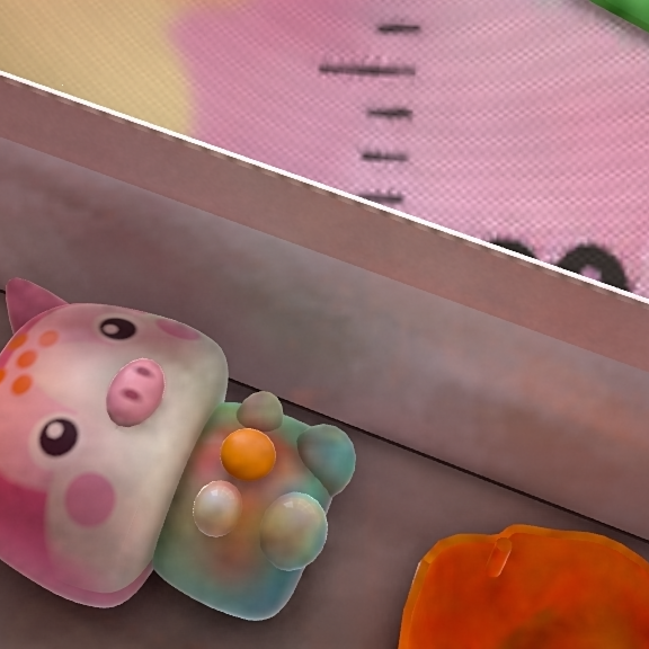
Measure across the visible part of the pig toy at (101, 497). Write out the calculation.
Physical size: about 4.9 cm
Opposite edges: (42, 586), (209, 336)
Apparent size = sqrt((209 - 42)^2 + (586 - 336)^2) = 301 px
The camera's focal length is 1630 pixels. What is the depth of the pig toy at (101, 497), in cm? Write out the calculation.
Depth = focal length * physical size / apparent size = 1630 * 4.9 / 301 = 26.5 cm
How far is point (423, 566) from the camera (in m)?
0.258
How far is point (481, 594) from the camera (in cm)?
27.3
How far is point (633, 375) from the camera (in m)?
0.255
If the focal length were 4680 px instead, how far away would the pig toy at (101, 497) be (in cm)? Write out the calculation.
Depth = focal length * physical size / apparent size = 4680 * 4.9 / 301 = 76.2 cm
